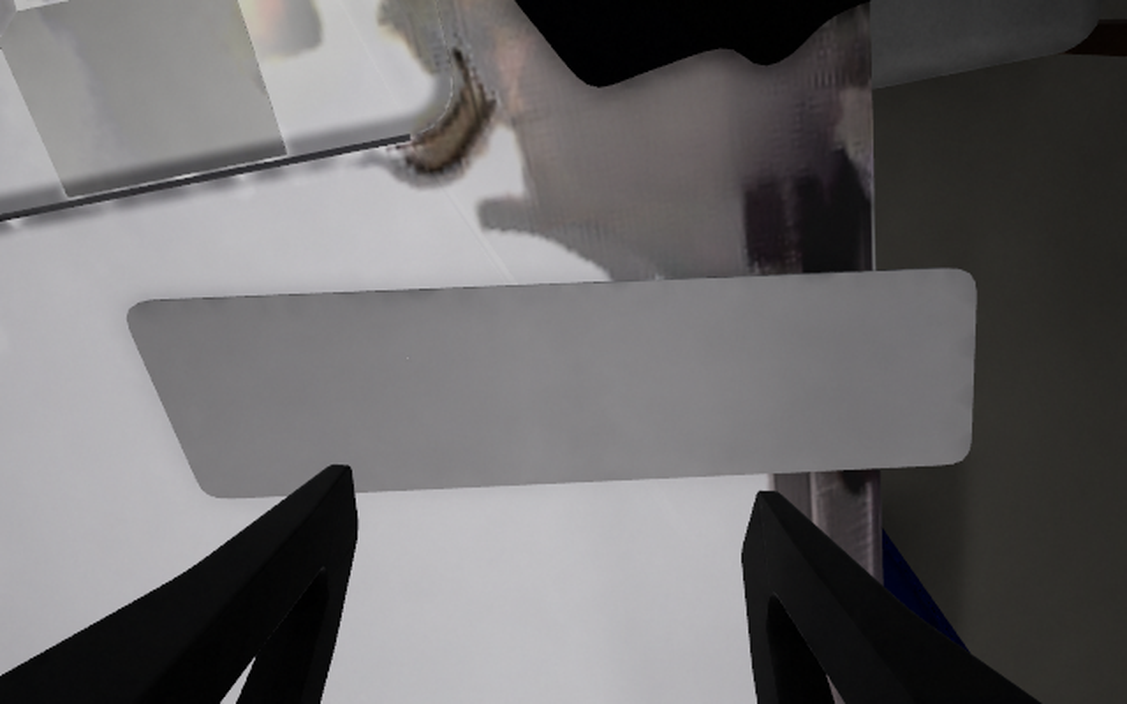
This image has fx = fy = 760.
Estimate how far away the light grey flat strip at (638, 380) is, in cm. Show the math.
Real size ≈ 28.3 cm
Endpoints: (160, 400), (973, 367)
Size in pixels = √((973 - 160)² + (400 - 367)²) = 814 px
Depth = focal length · real size / size in pixels = 760 · 28.3 / 814 = 26.4 cm
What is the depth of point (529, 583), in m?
0.299
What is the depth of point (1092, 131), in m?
0.983
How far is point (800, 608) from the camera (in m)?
0.091
